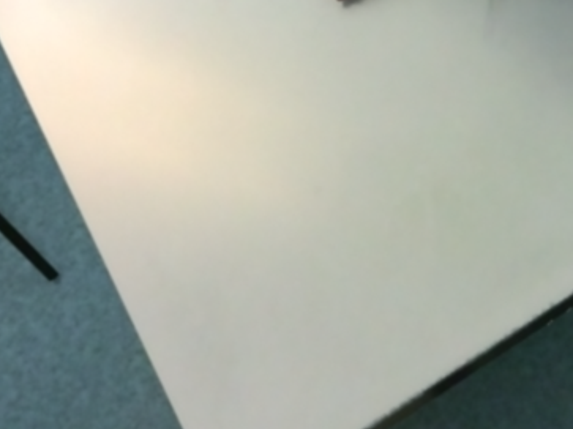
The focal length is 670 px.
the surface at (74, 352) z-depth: 1057 mm
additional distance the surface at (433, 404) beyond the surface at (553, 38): 683 mm
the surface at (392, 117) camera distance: 244 mm
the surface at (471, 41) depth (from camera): 245 mm
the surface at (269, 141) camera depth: 252 mm
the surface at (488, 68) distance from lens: 241 mm
